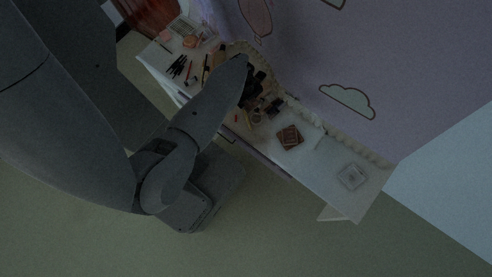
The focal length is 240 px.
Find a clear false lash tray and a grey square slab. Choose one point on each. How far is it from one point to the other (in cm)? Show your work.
Clear false lash tray: at (189, 10), depth ≈ 115.0 cm
Grey square slab: at (350, 178), depth ≈ 83.6 cm
Gap across the image ≈ 100.5 cm
Depth gap = 115.0 - 83.6 = 31.4 cm
Total distance = sqrt(gap across the image^2 + depth gap^2) = sqrt(100.5^2 + 31.4^2) = 105.3 cm
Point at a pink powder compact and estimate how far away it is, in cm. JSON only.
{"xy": [195, 44], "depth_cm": 111.8}
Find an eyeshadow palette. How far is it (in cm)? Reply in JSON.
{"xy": [289, 135], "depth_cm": 90.3}
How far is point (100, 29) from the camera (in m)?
0.460
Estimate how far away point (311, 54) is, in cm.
69.4
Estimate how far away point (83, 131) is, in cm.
28.1
